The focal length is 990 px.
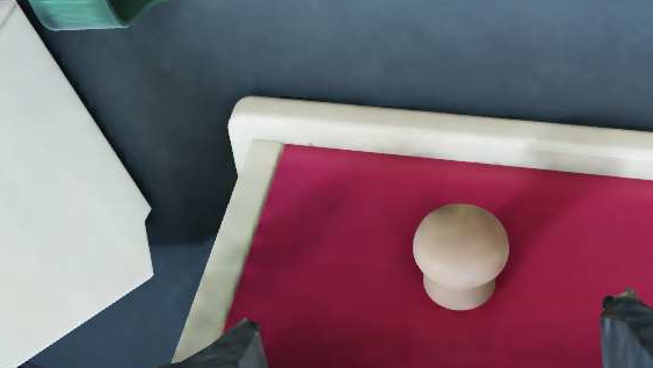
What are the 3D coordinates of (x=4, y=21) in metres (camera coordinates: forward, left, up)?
(0.287, 0.092, 0.046)

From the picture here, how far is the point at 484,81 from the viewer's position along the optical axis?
282mm

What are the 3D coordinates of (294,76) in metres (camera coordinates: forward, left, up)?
(0.296, 0.010, 0.032)

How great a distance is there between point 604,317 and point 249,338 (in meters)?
0.05

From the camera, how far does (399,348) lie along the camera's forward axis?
0.25 metres

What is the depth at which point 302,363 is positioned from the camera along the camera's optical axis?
0.25 metres

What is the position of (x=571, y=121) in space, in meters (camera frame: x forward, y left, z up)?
(0.287, -0.071, 0.018)

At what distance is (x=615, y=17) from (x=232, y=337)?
158 millimetres

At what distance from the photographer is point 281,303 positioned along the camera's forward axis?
0.26 metres

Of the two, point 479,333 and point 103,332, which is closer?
point 479,333

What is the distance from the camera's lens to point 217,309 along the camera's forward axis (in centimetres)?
26.0

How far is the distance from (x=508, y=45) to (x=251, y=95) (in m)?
0.08

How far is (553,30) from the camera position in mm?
264

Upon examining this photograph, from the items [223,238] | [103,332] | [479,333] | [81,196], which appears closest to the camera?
[479,333]

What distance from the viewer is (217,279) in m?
0.27

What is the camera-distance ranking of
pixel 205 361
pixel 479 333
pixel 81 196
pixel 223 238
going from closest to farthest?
1. pixel 205 361
2. pixel 479 333
3. pixel 223 238
4. pixel 81 196

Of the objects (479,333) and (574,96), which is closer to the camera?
(479,333)

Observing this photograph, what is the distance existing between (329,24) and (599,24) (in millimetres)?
73

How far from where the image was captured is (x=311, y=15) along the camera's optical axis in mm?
278

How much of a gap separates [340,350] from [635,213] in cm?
9.1

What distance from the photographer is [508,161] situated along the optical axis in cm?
28.8

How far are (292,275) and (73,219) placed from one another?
84 millimetres

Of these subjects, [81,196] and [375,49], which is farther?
[81,196]
